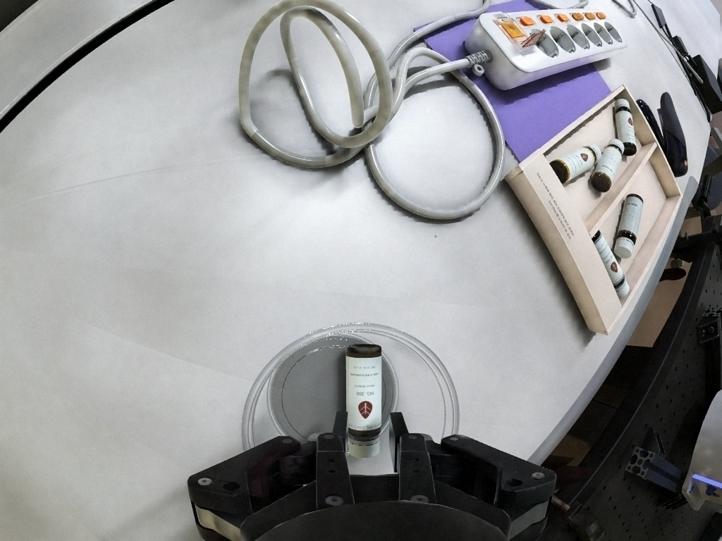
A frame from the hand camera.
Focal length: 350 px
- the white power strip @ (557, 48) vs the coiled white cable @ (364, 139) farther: The white power strip
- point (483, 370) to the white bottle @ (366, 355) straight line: 11.2 cm
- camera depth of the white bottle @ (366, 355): 21.5 cm
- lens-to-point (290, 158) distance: 23.5 cm
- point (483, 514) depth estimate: 8.3 cm
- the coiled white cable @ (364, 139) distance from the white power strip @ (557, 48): 26.3 cm
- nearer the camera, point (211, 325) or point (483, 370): Point (211, 325)
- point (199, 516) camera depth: 9.1 cm
